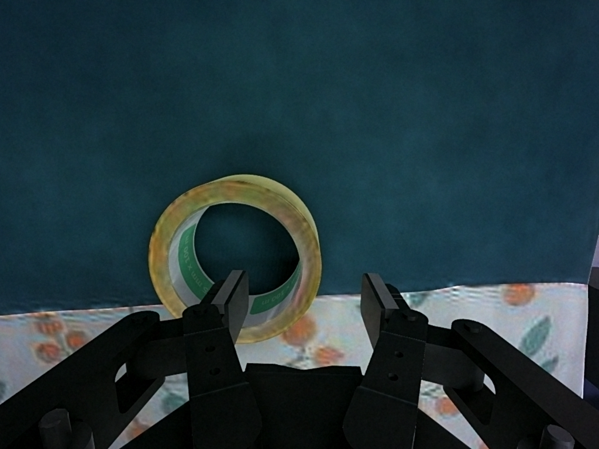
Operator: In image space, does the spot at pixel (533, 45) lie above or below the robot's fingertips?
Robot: above
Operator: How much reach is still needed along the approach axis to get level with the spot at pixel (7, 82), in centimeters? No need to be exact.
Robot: 7
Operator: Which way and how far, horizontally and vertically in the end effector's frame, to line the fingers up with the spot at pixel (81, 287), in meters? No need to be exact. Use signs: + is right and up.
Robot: -0.17, -0.03
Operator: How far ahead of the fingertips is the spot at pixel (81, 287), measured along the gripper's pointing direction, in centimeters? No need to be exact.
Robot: 7
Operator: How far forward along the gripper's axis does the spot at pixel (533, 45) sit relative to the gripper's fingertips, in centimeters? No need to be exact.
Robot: 7
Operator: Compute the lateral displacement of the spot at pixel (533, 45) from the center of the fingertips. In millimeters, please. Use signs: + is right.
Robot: 138
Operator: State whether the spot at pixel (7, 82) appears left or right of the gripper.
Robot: left
